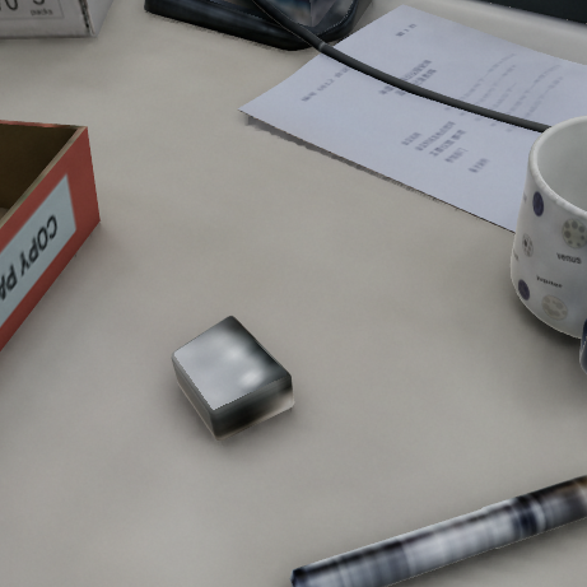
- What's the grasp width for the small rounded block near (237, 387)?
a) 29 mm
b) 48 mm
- b)
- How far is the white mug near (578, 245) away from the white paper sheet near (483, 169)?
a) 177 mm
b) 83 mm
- a)
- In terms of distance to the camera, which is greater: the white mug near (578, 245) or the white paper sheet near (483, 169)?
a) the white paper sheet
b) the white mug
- a)
